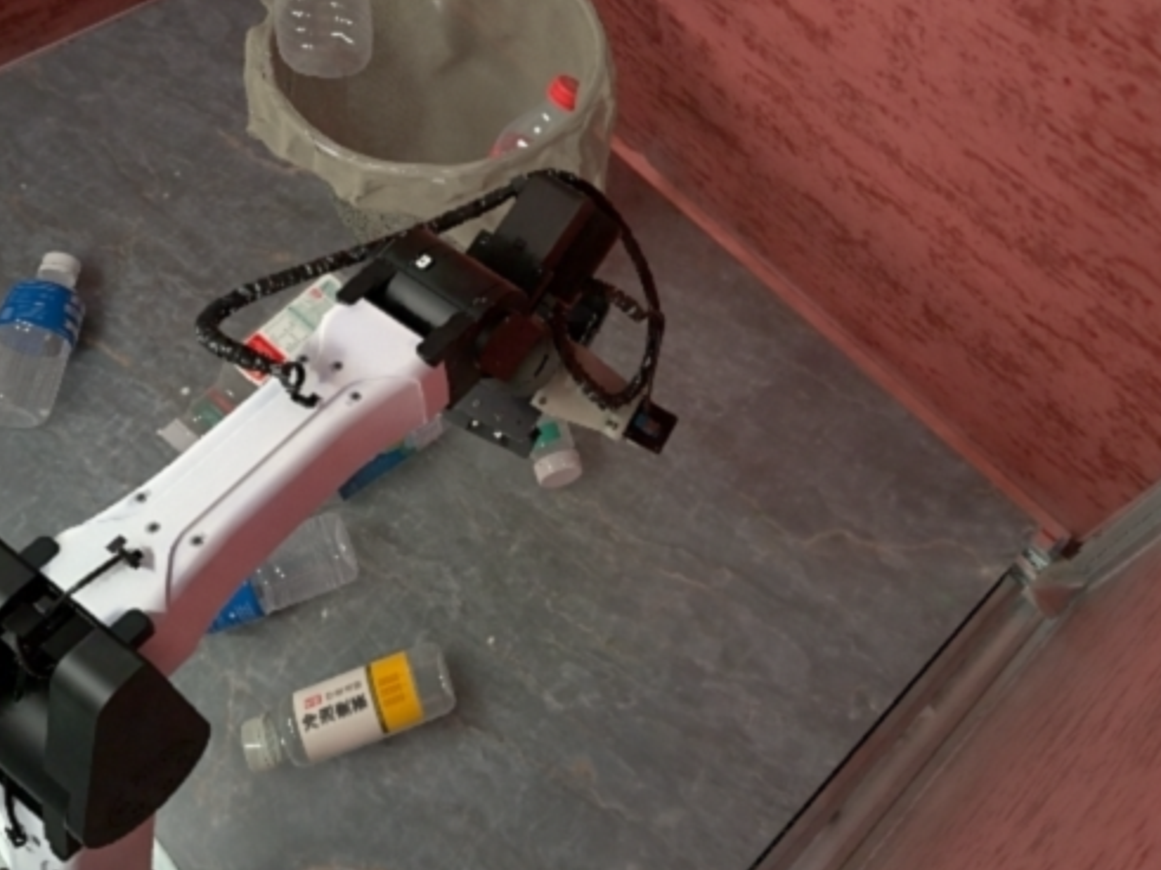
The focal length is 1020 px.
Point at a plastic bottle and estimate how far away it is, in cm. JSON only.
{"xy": [339, 710], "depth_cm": 76.0}
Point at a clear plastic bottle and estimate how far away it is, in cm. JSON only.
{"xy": [306, 1], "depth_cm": 66.4}
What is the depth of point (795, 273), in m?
1.068
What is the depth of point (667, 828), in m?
0.796
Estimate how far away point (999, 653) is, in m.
0.949
